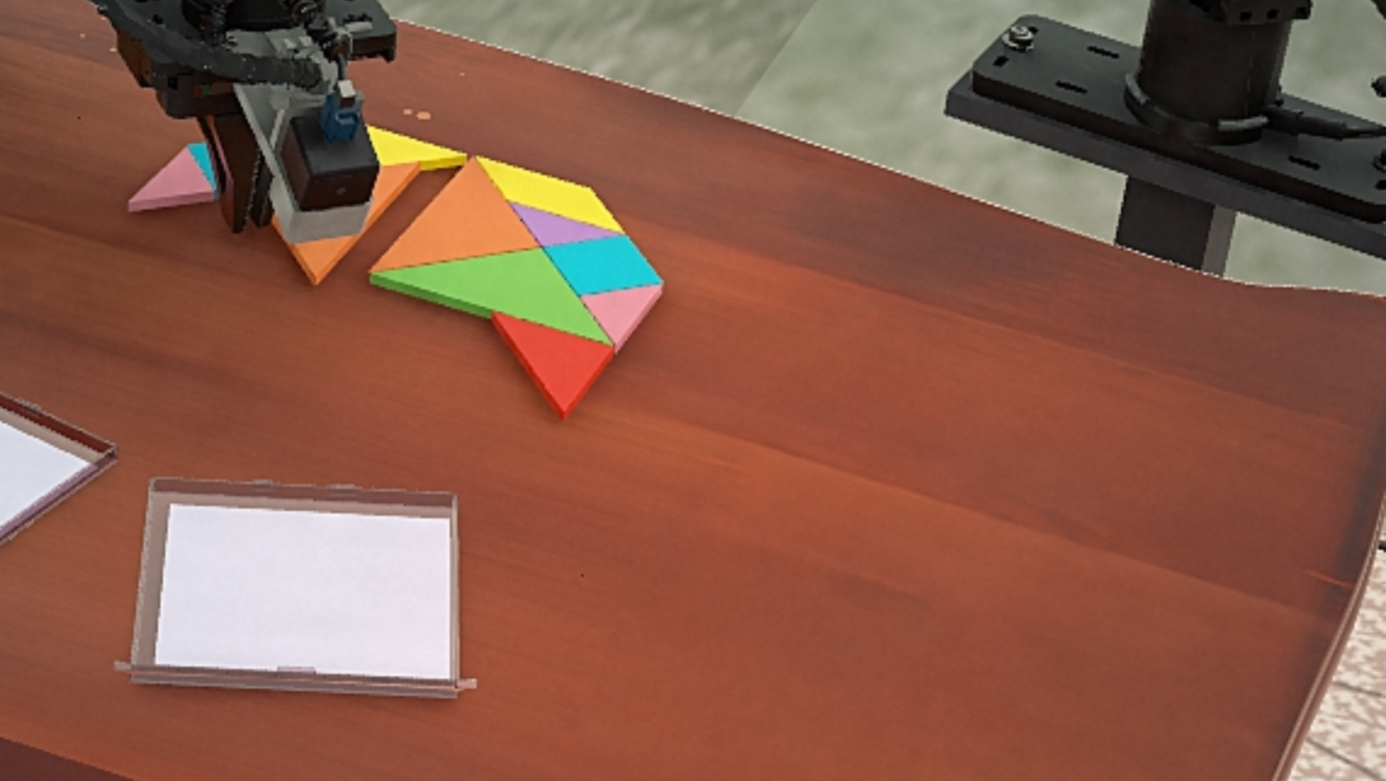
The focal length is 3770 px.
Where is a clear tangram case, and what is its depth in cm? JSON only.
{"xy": [365, 565], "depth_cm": 137.4}
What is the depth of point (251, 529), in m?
1.386
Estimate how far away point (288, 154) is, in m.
1.437
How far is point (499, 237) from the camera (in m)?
1.562
